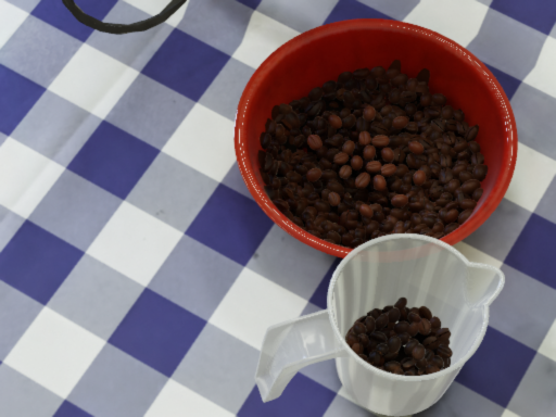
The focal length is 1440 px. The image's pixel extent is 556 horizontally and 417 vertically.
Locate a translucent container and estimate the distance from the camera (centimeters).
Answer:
[452,286], 78.8 centimeters

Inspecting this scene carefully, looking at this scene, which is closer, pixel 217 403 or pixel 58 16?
pixel 217 403

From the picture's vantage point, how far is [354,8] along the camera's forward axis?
3.087 ft

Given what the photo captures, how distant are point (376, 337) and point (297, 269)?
2.79 inches

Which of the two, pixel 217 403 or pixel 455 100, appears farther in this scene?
pixel 455 100

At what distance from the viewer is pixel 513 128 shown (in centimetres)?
83.6

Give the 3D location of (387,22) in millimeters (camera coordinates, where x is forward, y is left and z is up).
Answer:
(870, -66, 112)

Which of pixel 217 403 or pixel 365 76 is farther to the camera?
pixel 365 76

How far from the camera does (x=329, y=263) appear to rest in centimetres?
85.6

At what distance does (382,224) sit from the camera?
852 millimetres

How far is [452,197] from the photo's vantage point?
2.811ft

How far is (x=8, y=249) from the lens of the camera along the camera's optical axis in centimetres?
85.6

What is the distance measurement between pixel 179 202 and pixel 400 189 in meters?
0.13

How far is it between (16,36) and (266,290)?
239mm

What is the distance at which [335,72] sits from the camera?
889 mm

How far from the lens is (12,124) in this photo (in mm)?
895

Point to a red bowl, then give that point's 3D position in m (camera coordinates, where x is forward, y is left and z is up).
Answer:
(362, 40), at (0.875, -0.051, 0.102)

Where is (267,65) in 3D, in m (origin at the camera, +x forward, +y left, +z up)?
(0.853, 0.006, 0.084)

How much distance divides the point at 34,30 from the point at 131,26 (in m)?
0.19
